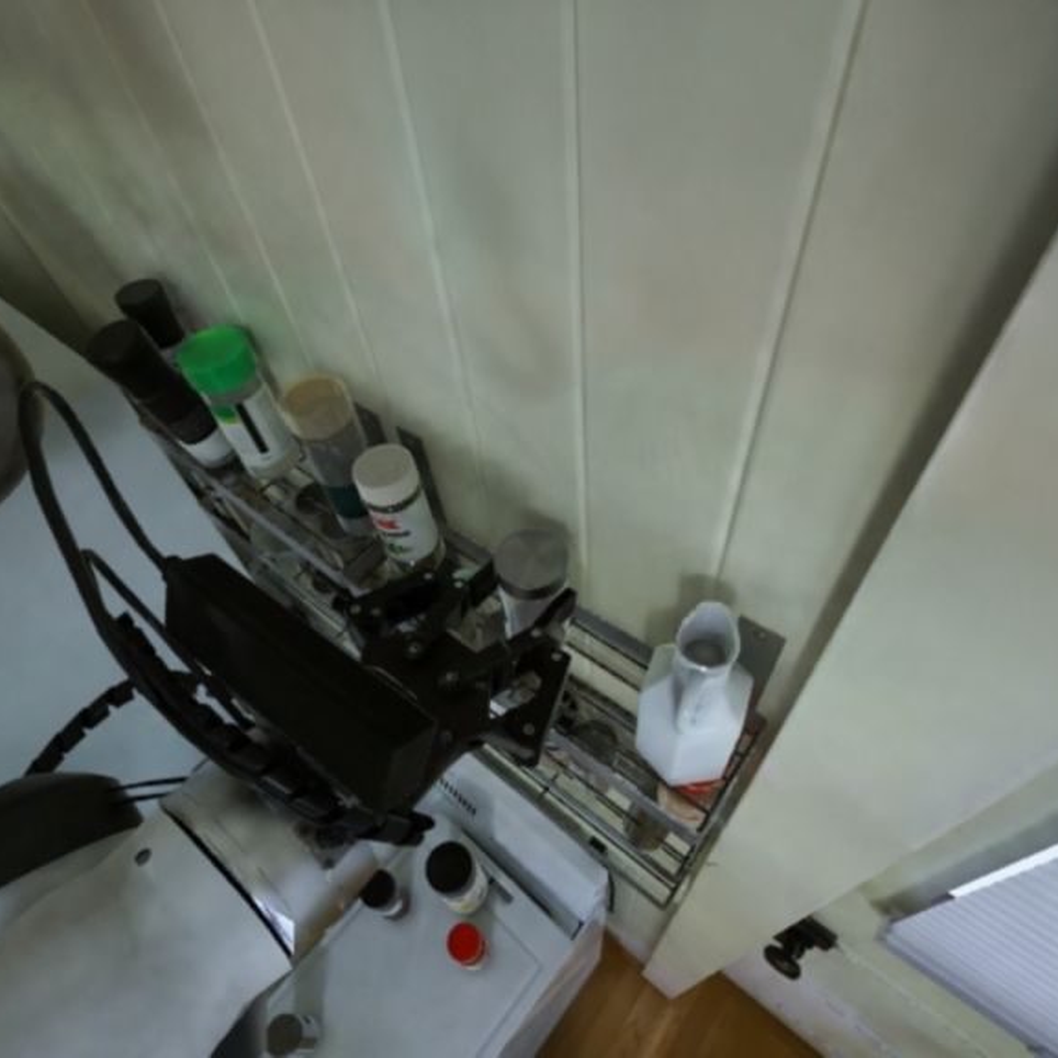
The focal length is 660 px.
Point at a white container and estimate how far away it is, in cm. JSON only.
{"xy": [676, 733], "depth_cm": 33.8}
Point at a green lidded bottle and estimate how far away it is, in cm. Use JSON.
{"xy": [252, 416], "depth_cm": 54.6}
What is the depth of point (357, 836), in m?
0.268
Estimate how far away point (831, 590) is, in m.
0.291
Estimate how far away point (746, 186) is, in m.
0.196
